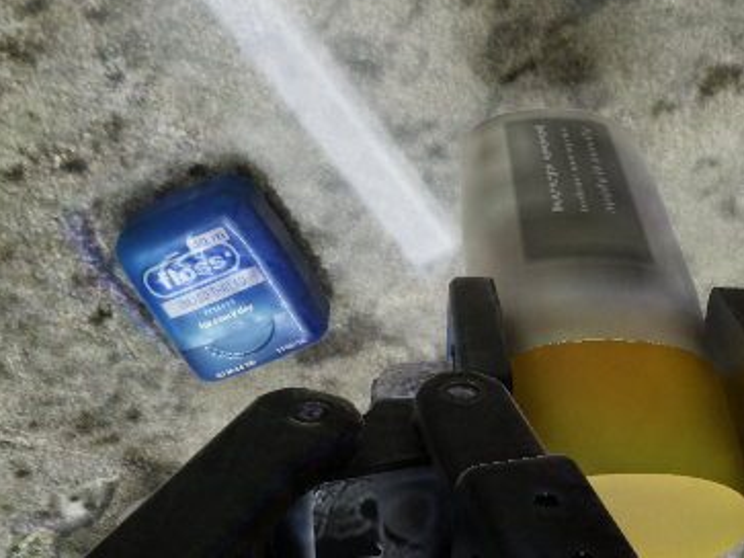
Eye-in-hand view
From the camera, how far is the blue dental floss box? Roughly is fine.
27 centimetres
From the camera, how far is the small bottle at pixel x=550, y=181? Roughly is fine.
20 centimetres
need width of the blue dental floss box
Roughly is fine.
4 centimetres
